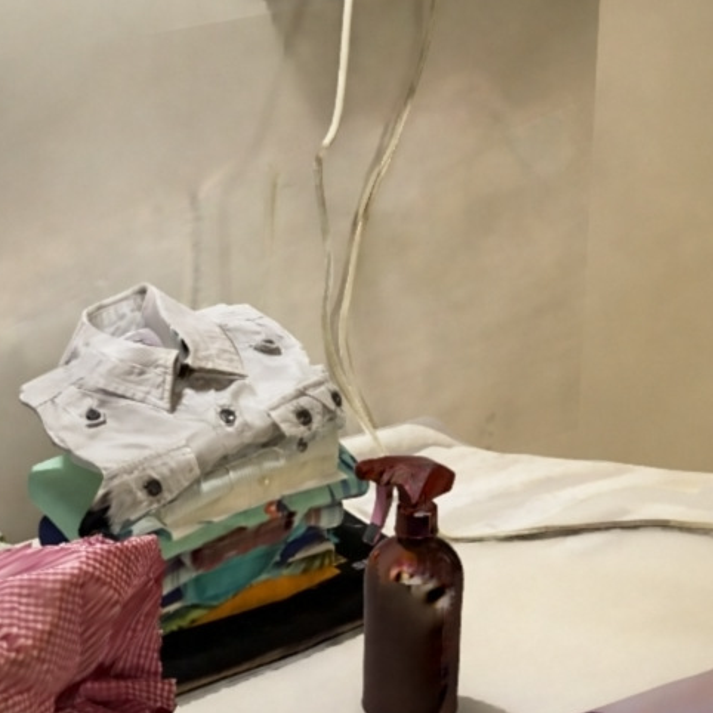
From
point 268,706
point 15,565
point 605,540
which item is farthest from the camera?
point 605,540

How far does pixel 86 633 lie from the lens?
1.269m

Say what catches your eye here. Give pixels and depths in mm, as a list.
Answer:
- dark brown spray bottle [413,620]: 1611 mm
- folded orange shirt [281,582]: 1764 mm
- pink gingham shirt [73,707]: 1285 mm

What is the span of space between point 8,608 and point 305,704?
0.493m

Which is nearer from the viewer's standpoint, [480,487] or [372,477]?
[372,477]

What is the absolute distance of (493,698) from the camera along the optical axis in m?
1.694

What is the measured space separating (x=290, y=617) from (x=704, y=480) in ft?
1.549

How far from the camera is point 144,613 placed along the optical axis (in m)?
1.377

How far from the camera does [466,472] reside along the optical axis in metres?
2.043

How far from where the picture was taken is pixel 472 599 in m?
1.832

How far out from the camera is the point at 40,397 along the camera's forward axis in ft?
5.657

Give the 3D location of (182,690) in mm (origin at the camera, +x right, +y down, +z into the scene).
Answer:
(-129, 247, 1680)

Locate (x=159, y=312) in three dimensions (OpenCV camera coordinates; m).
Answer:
(-0.156, -0.034, 1.789)

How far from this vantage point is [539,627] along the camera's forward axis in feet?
5.879

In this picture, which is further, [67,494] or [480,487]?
[480,487]

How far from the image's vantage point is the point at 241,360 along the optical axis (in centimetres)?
178.2

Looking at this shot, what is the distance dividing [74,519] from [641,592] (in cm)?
47.0

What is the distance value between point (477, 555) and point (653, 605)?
158mm
